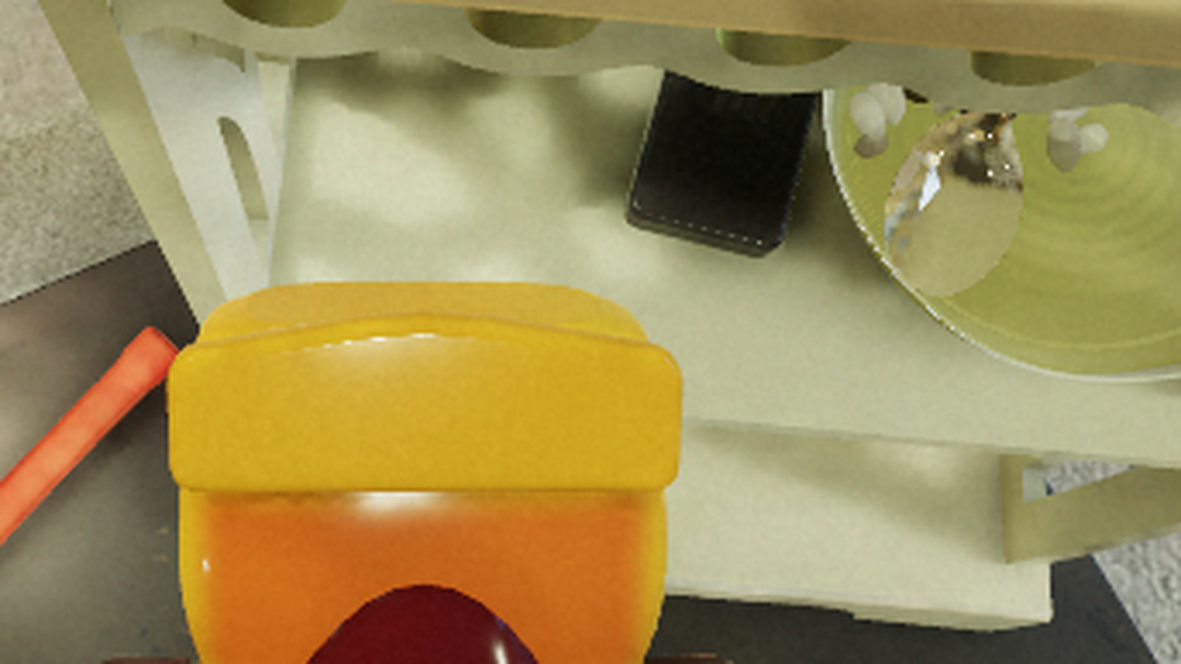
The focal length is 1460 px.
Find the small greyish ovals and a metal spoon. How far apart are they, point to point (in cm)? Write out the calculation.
Small greyish ovals: pixel (859, 108), depth ≈ 51.4 cm
Metal spoon: pixel (941, 211), depth ≈ 50.6 cm
Offset across the image ≈ 4.5 cm
Depth offset = 51.4 - 50.6 = 0.8 cm
Straight-line distance = √(offset across the image² + depth offset²) = √(4.5² + 0.8²) = 4.6 cm
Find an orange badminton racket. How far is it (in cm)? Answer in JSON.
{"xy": [46, 473], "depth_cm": 86.1}
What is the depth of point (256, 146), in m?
0.439
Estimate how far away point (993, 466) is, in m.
0.794
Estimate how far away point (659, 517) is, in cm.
8.3
